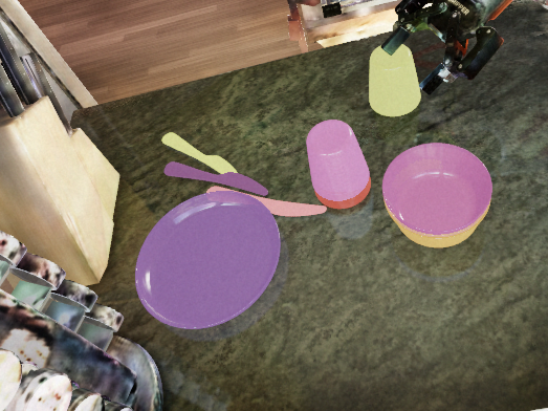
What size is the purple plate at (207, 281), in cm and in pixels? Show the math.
Real size ≈ 18.8 cm
Opposite edges: (152, 315), (263, 204)
Size in pixels = √((263 - 152)² + (315 - 204)²) = 157 px
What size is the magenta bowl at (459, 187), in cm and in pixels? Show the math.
Real size ≈ 11.4 cm
Opposite edges: (402, 153), (472, 223)
Size in pixels = √((472 - 402)² + (223 - 153)²) = 99 px
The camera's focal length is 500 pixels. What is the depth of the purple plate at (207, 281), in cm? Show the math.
Depth = focal length · real size / size in pixels = 500 · 18.8 / 157 = 59.9 cm
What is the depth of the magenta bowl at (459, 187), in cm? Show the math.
Depth = focal length · real size / size in pixels = 500 · 11.4 / 99 = 57.6 cm
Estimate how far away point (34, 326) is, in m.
0.40
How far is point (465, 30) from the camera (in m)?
0.59
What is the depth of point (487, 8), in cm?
57.5
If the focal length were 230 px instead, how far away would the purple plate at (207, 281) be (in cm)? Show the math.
Depth = focal length · real size / size in pixels = 230 · 18.8 / 157 = 27.5 cm
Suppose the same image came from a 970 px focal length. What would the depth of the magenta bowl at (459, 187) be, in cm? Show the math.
Depth = focal length · real size / size in pixels = 970 · 11.4 / 99 = 111.7 cm
